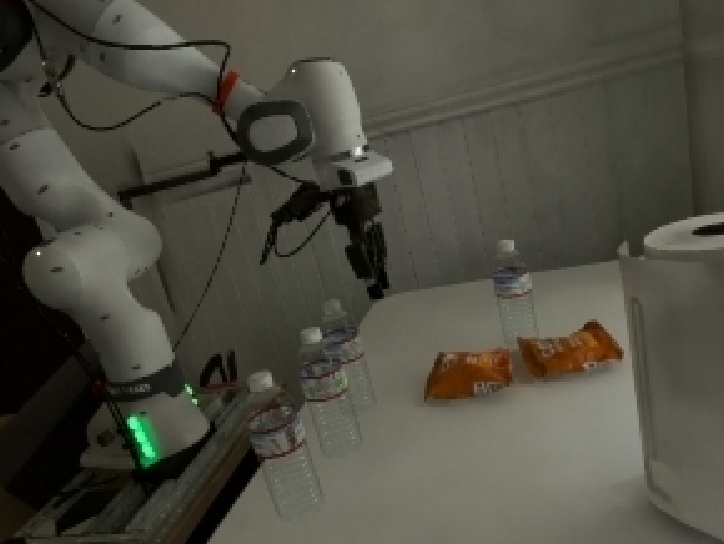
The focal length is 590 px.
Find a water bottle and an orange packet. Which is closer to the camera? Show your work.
Water bottle: pixel (293, 487), depth ≈ 72.4 cm
Orange packet: pixel (475, 370), depth ≈ 94.4 cm
Depths: 72.4 < 94.4
Closer to the camera: water bottle
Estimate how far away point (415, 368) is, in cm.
110.9
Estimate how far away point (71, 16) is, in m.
0.78
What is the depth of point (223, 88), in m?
0.91
